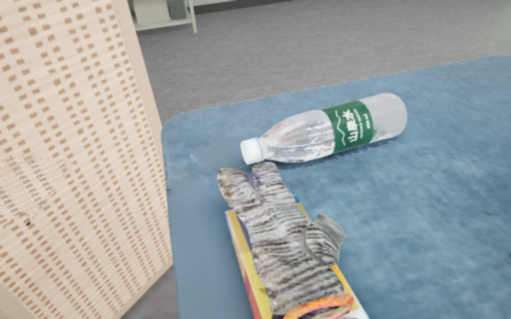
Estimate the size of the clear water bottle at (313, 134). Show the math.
Real span: about 20.5 cm
Edge pixels: (260, 149), (405, 109)
Span in the image = sqrt((405 - 260)^2 + (149 - 109)^2) = 150 px
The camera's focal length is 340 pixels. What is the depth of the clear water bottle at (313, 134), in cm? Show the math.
Depth = focal length * real span / span in the image = 340 * 20.5 / 150 = 46.5 cm
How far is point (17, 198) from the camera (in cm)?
64.9
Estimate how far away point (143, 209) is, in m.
0.944
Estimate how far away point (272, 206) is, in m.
0.319
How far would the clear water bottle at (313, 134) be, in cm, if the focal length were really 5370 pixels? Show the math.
Depth = focal length * real span / span in the image = 5370 * 20.5 / 150 = 733.9 cm
